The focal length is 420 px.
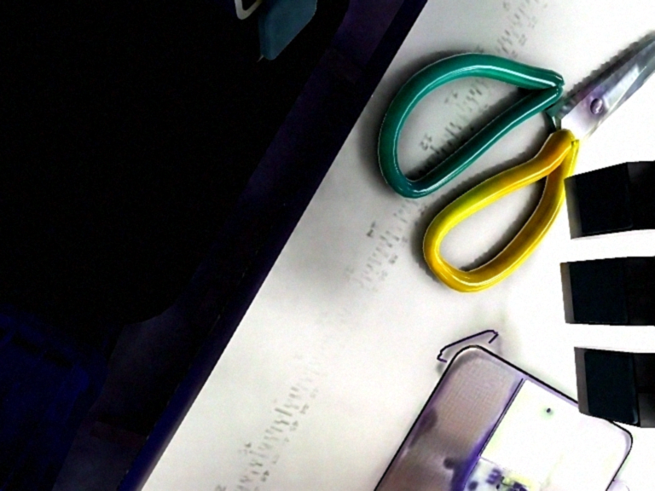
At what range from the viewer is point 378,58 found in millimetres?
216

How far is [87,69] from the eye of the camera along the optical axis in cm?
46.5

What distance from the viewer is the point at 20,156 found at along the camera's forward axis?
0.46 metres

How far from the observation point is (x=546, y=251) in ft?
0.80

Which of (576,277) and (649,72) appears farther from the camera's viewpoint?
(649,72)

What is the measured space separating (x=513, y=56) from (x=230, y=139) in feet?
1.25

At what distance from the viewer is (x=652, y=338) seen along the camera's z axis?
0.29 m

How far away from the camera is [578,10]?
0.726 ft

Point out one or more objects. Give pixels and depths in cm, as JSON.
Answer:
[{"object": "sewing machine slide plate", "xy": [533, 436], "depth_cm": 27.0}]

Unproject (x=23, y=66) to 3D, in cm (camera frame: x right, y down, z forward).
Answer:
(-32.0, -18.8, 43.8)

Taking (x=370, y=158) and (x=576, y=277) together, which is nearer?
(x=576, y=277)

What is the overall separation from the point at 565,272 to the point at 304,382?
0.13 metres

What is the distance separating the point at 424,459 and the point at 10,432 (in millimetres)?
424

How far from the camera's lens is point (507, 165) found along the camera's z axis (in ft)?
0.74

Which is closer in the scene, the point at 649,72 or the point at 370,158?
the point at 370,158

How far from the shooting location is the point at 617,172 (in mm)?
146

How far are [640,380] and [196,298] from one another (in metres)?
0.89

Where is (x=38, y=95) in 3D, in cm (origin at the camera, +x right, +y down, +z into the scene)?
(-31.7, -16.5, 45.6)
